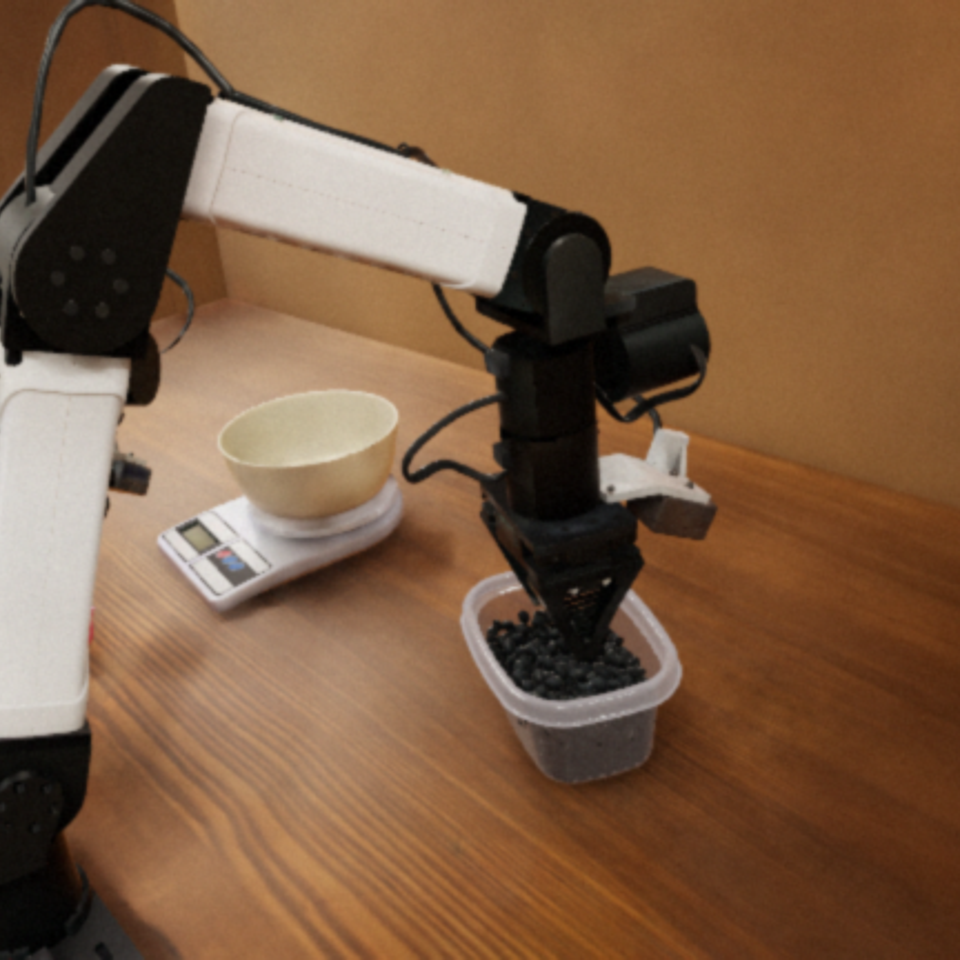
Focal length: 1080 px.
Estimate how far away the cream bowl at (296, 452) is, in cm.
101.8
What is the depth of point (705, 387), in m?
1.09
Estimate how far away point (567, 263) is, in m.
0.56
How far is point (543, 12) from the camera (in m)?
1.08
